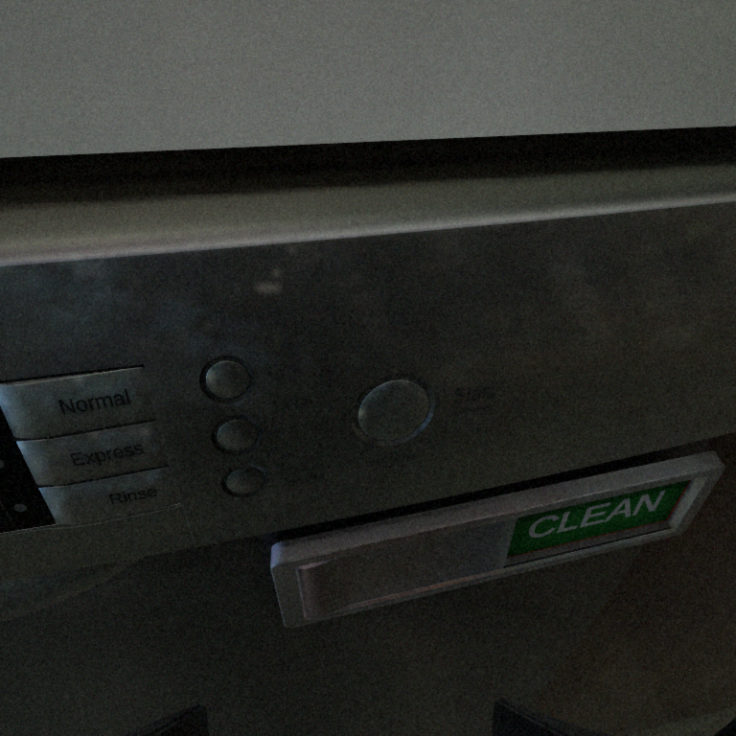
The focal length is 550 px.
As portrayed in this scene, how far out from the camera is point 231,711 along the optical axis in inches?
11.50

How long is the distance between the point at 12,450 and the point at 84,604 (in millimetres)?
89

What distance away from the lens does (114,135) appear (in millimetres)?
111

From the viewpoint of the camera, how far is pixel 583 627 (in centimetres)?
34.6

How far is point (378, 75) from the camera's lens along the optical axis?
11.4cm

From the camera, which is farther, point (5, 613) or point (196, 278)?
point (5, 613)

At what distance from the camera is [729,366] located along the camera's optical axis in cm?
17.5

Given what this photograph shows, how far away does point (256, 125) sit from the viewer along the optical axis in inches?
4.53

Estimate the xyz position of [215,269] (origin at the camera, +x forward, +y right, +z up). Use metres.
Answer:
(0.117, -0.033, 0.021)

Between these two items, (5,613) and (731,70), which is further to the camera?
(5,613)

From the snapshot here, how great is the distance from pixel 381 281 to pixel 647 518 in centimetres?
18.3

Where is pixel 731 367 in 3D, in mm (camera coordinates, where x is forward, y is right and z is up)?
(176, 117, 0)

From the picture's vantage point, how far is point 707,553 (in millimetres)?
358

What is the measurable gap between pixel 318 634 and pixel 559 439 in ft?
0.503

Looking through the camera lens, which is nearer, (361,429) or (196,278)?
(196,278)

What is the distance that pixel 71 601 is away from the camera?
0.610 ft

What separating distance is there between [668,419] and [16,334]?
188 mm
